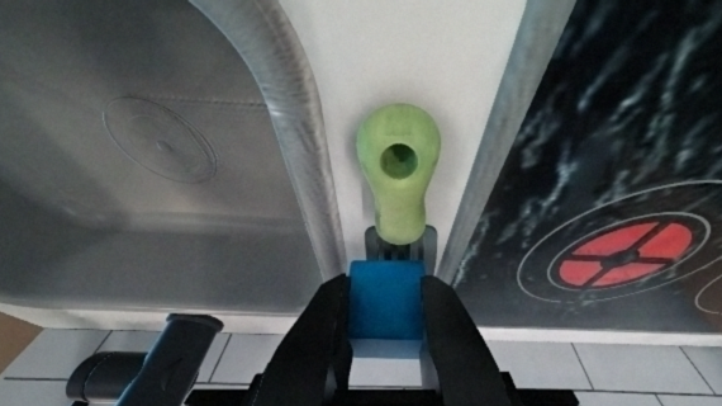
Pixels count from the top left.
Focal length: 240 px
### Left or right of the gripper: the black cylinder?
left

### What is the forward (approach-axis) distance from the jaw tips to the black cylinder?
around 8 mm

### State the up/down offset of the black cylinder from the gripper's pointing line in the gripper's frame.
81 mm down

